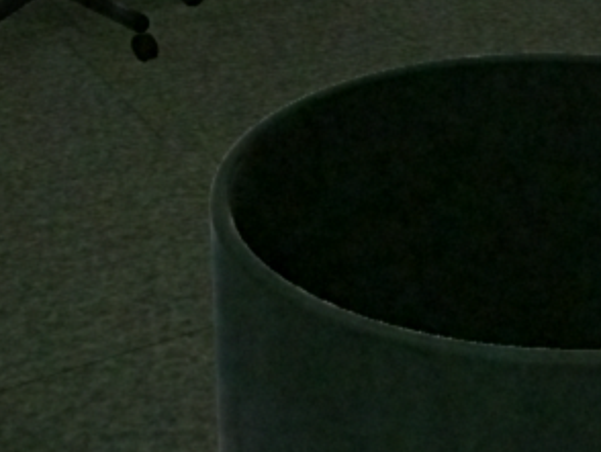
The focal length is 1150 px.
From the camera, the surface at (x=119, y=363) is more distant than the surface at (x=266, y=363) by 124.4 cm.
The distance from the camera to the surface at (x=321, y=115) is 21.3 cm.
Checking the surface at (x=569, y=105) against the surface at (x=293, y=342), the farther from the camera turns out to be the surface at (x=569, y=105).
